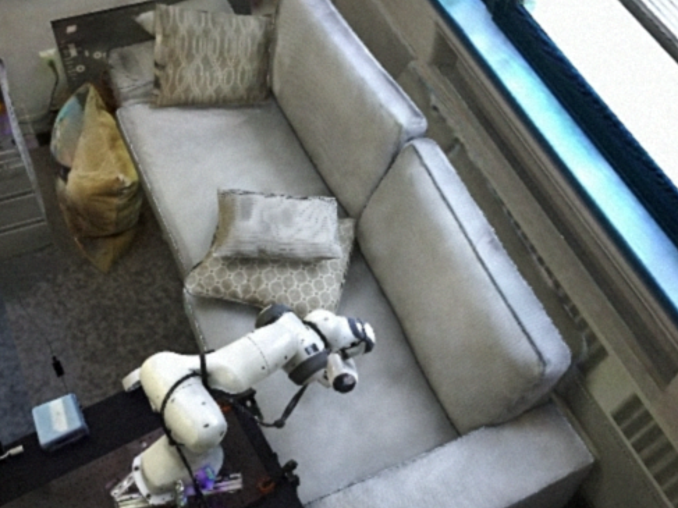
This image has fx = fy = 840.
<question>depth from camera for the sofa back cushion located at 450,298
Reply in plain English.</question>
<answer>Roughly 2.62 metres from the viewpoint.</answer>
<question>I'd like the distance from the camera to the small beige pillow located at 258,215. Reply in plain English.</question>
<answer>Close to 2.76 metres.</answer>
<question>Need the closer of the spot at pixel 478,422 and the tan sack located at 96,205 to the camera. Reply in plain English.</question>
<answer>Looks like the spot at pixel 478,422.</answer>
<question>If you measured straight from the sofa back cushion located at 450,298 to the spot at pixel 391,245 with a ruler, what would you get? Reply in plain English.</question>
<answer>Straight line: 0.32 metres.</answer>
